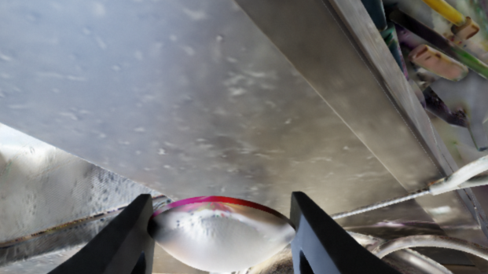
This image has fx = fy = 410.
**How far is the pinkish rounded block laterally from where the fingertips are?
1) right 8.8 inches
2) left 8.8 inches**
1) right 8.8 inches

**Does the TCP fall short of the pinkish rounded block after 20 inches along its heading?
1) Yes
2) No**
2) No

